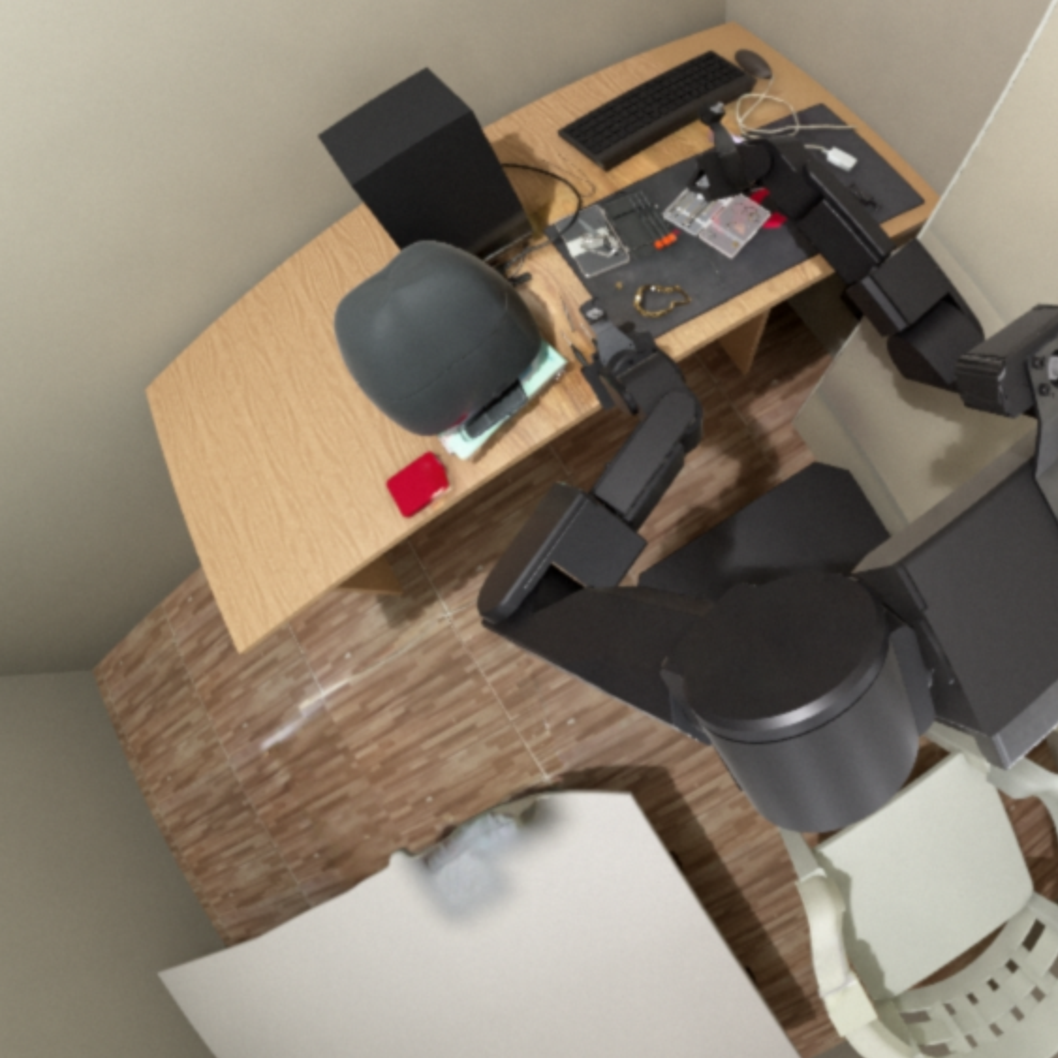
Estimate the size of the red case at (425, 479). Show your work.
Actual size ~ 8.9 cm
Endpoints: (394, 500), (445, 467)
Size in the image = sqrt((445 - 394)**2 + (500 - 467)**2) = 61 px
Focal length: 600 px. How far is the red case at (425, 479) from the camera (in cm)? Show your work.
Depth = focal length * actual size / size in the image = 600 * 8.9 / 61 = 87.5 cm
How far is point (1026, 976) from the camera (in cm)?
79.2
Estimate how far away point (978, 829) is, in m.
0.976
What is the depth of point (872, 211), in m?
0.758
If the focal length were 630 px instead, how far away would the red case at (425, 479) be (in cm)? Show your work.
Depth = focal length * actual size / size in the image = 630 * 8.9 / 61 = 91.9 cm
